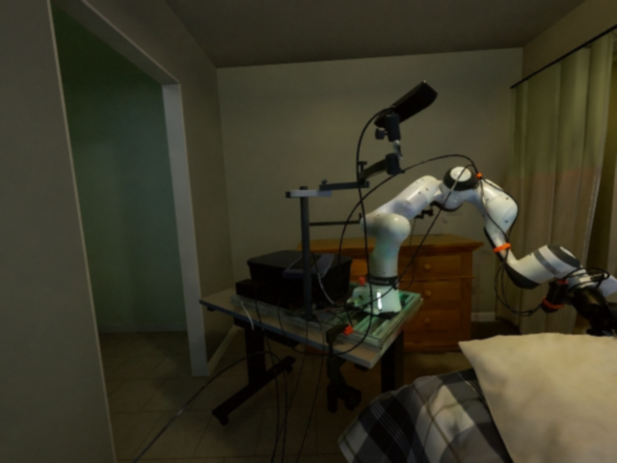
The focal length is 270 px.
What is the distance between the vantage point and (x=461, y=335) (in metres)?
2.06

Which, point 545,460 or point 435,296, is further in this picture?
point 435,296

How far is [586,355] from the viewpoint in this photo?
0.64 metres

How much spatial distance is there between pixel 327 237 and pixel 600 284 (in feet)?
6.17

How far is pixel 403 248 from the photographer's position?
1949 mm

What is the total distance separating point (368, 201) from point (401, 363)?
160.4cm

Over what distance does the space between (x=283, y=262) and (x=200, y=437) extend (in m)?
1.05

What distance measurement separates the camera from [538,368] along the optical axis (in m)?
0.63

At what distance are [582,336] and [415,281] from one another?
1295 mm

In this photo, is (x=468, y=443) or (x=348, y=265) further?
(x=348, y=265)

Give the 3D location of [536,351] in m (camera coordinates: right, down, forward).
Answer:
(0.586, 0.309, 0.687)

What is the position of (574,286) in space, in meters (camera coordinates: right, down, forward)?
(0.813, 0.170, 0.818)

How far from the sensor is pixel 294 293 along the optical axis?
4.137 ft

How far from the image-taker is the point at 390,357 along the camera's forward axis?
3.465 ft

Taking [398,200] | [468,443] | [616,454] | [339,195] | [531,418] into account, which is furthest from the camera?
[339,195]

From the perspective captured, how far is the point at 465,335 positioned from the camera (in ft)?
6.74

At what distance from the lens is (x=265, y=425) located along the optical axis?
4.860 ft

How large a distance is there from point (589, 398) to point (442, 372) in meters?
1.52

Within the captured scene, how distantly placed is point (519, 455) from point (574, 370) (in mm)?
240

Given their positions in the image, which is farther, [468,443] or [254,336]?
[254,336]

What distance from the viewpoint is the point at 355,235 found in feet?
8.25

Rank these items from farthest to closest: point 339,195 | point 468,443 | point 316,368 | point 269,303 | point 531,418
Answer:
point 339,195, point 316,368, point 269,303, point 468,443, point 531,418

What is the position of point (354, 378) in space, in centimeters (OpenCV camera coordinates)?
(31.5, 101.0, 183.5)
